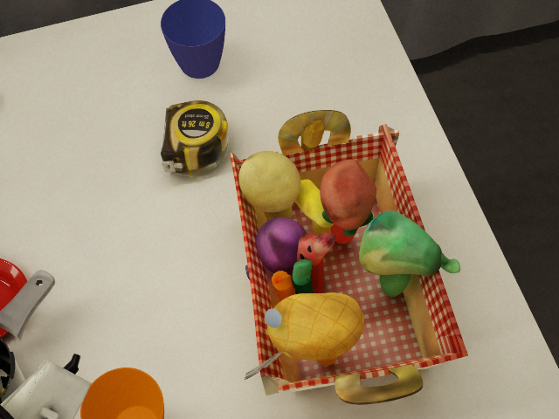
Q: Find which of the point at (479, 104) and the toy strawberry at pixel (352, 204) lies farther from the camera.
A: point at (479, 104)
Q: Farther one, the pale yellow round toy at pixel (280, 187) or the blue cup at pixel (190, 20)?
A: blue cup
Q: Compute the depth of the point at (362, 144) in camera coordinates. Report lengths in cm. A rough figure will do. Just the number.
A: 88
